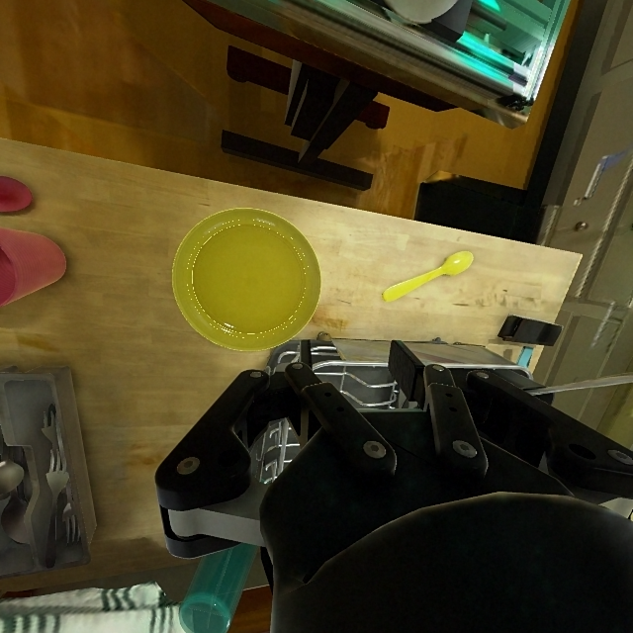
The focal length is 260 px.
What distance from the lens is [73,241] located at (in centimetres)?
29.3

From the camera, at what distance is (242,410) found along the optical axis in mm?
92

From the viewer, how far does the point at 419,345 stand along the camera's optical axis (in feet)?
1.211

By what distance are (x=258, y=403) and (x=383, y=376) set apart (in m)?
0.361

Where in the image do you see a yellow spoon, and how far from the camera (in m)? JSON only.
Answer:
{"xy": [456, 262], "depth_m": 0.402}

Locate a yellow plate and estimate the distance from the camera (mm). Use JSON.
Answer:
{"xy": [250, 267], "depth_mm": 343}

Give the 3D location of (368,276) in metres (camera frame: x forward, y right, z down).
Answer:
(0.389, 0.078, -0.061)

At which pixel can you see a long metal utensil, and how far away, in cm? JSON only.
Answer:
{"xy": [617, 380], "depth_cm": 25.0}

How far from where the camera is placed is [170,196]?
301 millimetres

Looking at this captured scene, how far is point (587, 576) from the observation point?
2.8cm

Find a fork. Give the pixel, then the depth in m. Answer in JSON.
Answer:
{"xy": [56, 483], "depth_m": 0.336}

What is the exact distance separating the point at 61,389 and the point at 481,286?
620 millimetres

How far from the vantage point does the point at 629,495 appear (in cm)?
7.2

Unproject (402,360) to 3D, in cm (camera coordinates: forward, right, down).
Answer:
(14.9, 4.9, 2.5)

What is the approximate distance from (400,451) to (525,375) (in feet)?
1.331

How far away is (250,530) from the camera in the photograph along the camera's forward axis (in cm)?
6.4

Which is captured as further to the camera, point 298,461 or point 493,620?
point 298,461

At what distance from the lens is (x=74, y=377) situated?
1.105 feet

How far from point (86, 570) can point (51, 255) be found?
0.530m

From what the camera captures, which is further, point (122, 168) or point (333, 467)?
point (122, 168)

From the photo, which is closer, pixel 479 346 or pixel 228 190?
pixel 228 190
